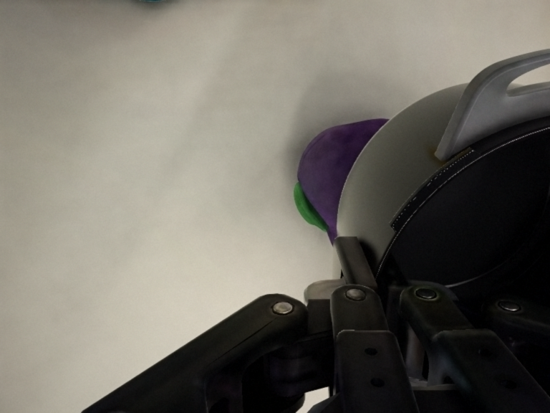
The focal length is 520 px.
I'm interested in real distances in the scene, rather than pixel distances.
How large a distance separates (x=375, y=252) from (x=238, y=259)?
180mm

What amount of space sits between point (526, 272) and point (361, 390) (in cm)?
18.0

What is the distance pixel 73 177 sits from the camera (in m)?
0.297

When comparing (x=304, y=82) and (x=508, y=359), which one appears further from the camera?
(x=304, y=82)

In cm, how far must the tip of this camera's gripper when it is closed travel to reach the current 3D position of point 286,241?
14.5

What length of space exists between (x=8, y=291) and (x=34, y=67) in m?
0.134

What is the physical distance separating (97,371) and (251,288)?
114mm

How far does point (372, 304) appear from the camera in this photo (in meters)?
0.123

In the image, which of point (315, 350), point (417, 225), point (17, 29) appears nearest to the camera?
point (315, 350)

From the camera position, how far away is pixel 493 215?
231 mm

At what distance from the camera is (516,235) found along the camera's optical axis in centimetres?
23.5

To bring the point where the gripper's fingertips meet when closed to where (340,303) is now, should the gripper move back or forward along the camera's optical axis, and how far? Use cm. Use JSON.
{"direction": "back", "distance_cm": 5.1}

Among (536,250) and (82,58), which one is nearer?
(536,250)

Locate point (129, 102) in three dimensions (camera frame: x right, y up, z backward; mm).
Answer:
(-80, 57, -286)

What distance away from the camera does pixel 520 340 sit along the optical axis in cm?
11.7

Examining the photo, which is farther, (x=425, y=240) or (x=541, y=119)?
(x=425, y=240)

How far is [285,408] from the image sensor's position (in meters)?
0.123

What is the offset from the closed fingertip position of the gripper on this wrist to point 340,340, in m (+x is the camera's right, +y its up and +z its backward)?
(-0.014, -0.007, 0.072)

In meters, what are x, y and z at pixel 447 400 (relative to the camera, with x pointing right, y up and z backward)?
(0.032, -0.036, -0.096)

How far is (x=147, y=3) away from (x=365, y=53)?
0.119 metres

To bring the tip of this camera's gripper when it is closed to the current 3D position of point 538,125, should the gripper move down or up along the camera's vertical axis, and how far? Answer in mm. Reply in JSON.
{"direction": "up", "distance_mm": 40}

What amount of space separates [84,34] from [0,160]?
0.280 ft

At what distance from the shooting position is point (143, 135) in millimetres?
292

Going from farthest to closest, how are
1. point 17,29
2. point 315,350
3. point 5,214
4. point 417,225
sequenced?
point 5,214 → point 17,29 → point 417,225 → point 315,350

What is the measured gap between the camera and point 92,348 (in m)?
0.331

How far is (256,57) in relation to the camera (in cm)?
28.4

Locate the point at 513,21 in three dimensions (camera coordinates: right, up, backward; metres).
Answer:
(0.131, 0.102, -0.287)
